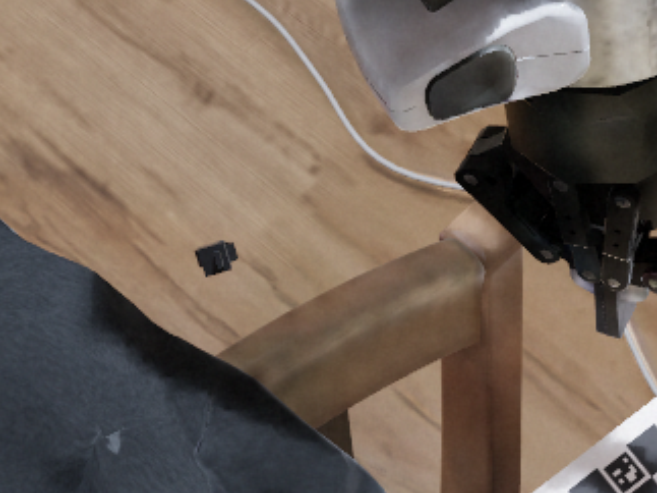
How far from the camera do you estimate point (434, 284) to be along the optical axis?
680 mm

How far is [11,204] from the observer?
172.7 cm

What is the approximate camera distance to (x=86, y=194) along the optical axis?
173.8 cm

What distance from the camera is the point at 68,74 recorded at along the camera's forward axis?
1.83 m

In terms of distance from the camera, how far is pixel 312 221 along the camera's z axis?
1731 mm

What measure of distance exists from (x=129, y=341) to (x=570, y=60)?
21.2 cm

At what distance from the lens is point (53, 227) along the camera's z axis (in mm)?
1714

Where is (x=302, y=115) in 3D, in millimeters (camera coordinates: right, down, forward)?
(-32, -163, 1809)

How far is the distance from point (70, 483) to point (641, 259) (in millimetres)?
241

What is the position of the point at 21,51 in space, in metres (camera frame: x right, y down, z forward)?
(-0.384, -0.243, 1.842)

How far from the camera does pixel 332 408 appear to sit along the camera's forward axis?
0.71 m

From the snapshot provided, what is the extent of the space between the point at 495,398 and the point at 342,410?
110mm

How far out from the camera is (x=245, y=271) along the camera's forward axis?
5.552 feet

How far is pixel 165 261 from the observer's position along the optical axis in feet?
5.56

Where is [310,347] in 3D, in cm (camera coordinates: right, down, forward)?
(-0.8, 4.6, 65.6)

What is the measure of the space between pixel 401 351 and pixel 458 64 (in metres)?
0.28
